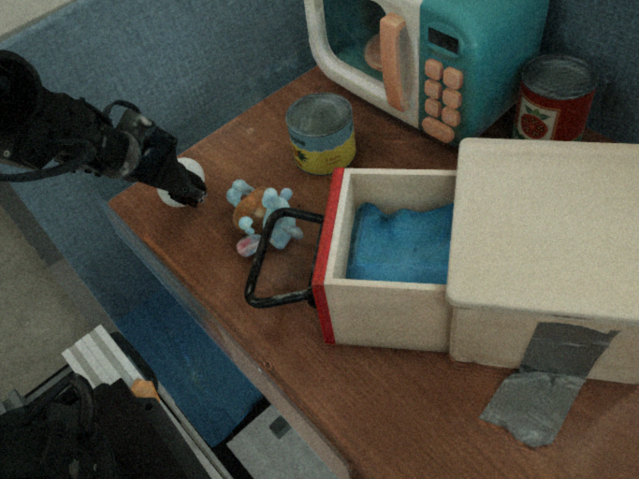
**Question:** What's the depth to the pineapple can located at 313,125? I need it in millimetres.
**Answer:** 567 mm

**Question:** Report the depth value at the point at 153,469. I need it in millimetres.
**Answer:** 399 mm

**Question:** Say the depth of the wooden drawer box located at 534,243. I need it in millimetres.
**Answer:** 393 mm

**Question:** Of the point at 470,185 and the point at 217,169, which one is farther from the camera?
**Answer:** the point at 217,169

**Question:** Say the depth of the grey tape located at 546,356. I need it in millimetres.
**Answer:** 424 mm

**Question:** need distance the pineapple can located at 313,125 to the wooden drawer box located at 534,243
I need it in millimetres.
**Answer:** 252 mm

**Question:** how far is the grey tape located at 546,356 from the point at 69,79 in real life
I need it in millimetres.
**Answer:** 513 mm

